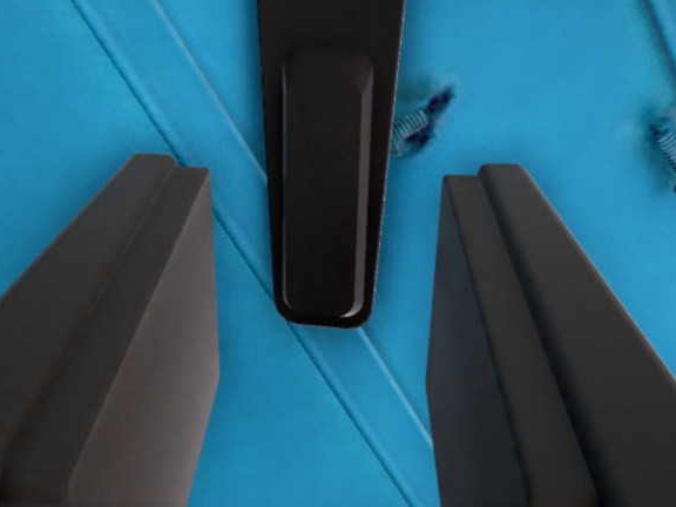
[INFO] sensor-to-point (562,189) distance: 9 cm.
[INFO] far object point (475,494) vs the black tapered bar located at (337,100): The black tapered bar located at (337,100).
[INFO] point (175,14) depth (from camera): 8 cm.
